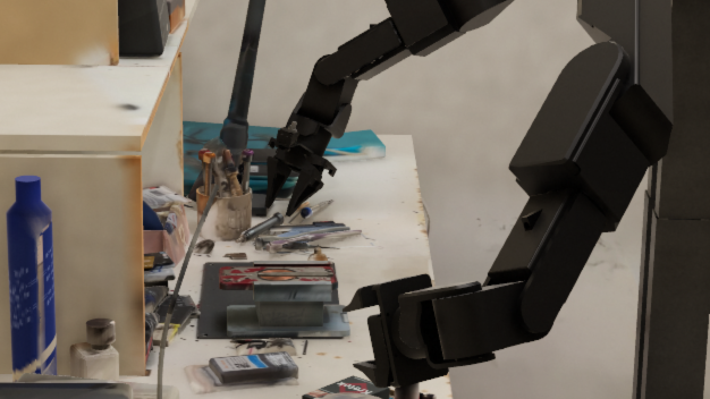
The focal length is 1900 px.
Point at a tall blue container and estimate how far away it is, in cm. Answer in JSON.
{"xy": [40, 340], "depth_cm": 226.8}
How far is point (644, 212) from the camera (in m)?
2.554
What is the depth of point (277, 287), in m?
2.476
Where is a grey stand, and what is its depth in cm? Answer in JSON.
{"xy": [302, 303], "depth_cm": 250.1}
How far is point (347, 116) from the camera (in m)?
2.996
